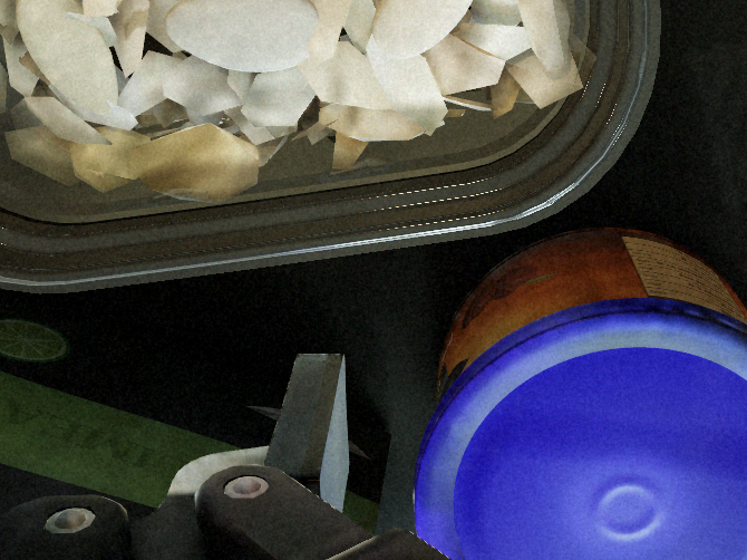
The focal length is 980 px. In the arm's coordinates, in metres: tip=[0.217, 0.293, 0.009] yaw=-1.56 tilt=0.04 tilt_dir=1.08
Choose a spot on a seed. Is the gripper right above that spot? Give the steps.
Seed: pixel (84, 64)
Going straight down, the gripper lands at: (588, 342)
Error right in the image ≈ -0.096 m
Error up in the image ≈ 0.045 m
Image right, in the arm's axes = (cos(yaw), sin(yaw)) = (cos(-1.56), sin(-1.56)) = (0.011, -1.000)
Image up, in the arm's axes = (-sin(yaw), cos(yaw)) = (1.000, 0.011)
Move = error right * image right + error up * image up = -0.096 * (0.011, -1.000) + 0.045 * (1.000, 0.011) = (0.044, 0.096) m
Goal = tip + move = (0.217, 0.293) + (0.044, 0.096) = (0.261, 0.389) m
Length of the move = sqrt(0.044^2 + 0.096^2) = 0.106 m
Lined up (within 0.02 m)? 0.106 >= 0.02, so no
